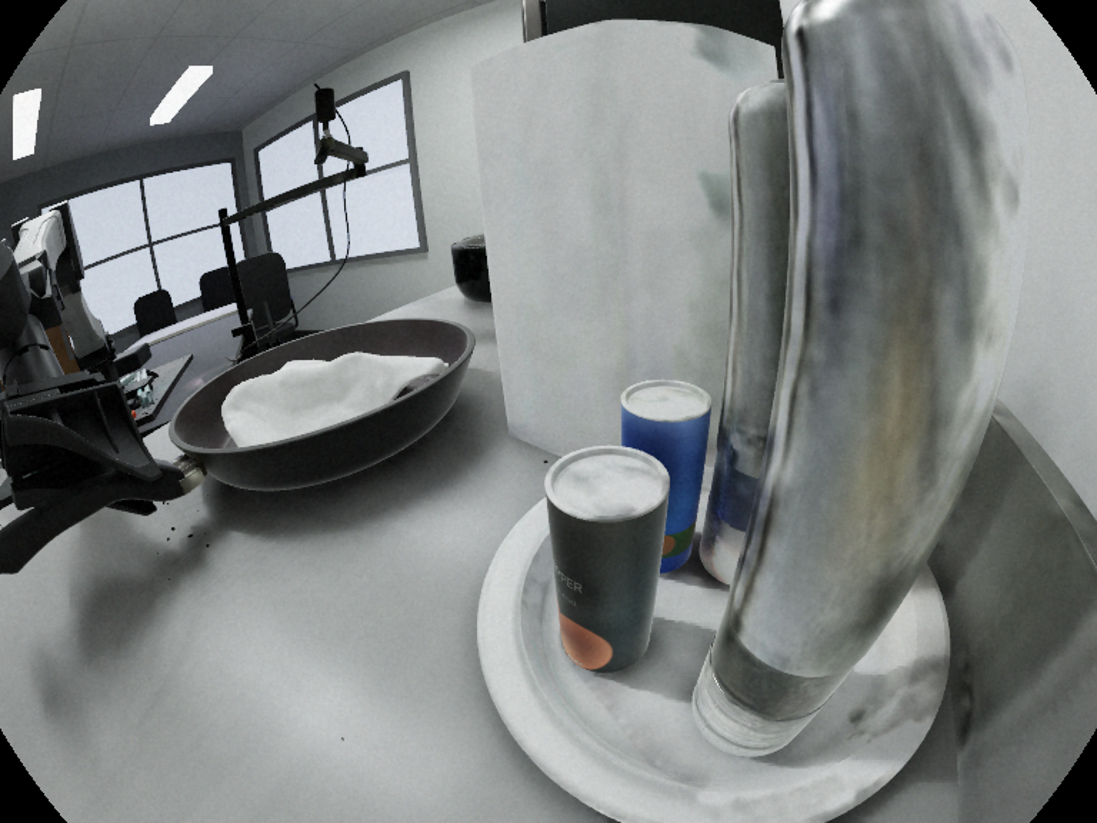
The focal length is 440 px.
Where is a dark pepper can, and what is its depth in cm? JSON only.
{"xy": [612, 540], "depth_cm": 12.2}
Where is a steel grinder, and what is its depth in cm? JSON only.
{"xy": [856, 390], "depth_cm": 5.8}
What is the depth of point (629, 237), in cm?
21.8
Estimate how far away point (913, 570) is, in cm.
6.5
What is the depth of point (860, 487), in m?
0.062
